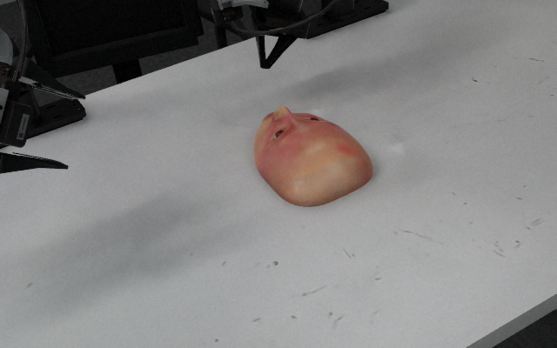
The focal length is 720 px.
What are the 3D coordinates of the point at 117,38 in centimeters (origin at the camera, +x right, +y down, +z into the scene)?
(-41.1, -34.4, 182.2)

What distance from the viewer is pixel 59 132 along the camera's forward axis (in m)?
1.157

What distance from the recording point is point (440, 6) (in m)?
1.396

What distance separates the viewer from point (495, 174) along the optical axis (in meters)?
0.941

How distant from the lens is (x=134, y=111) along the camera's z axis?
118.6cm

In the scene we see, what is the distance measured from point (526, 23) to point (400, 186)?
0.541 metres

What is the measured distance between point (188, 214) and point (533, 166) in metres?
0.459

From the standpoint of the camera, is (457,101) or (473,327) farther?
(457,101)

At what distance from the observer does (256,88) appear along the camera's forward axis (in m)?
1.206

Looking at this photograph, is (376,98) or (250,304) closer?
(250,304)

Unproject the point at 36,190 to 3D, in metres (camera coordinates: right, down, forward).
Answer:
(-0.348, 0.023, 1.029)

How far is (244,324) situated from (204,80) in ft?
1.922

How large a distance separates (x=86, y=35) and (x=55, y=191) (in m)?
0.866

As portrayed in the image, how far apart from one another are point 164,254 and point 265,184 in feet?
0.578

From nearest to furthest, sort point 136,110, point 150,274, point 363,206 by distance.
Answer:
point 150,274 < point 363,206 < point 136,110

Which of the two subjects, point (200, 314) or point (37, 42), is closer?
point (200, 314)

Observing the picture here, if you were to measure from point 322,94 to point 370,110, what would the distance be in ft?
0.318

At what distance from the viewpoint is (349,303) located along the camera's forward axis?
0.782m

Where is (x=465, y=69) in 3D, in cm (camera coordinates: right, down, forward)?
(30.8, -17.3, 118.1)

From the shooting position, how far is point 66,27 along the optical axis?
175.1 cm

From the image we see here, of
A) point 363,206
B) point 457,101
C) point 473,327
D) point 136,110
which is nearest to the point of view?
point 473,327

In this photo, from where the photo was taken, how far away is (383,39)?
1.305 meters

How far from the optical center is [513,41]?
124.3 cm
